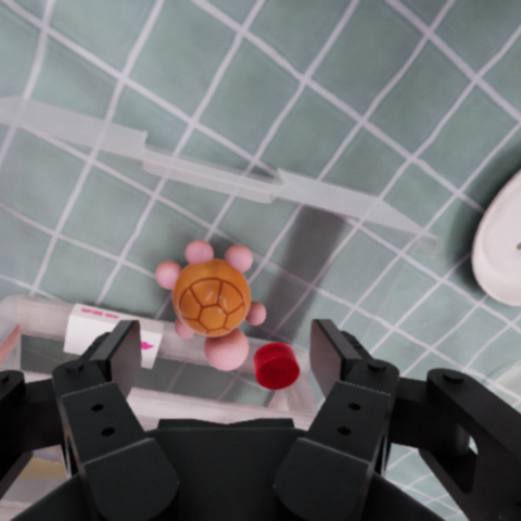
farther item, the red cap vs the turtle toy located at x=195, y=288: The red cap
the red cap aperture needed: 2.9 cm
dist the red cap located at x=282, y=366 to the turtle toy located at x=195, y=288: 10.4 cm
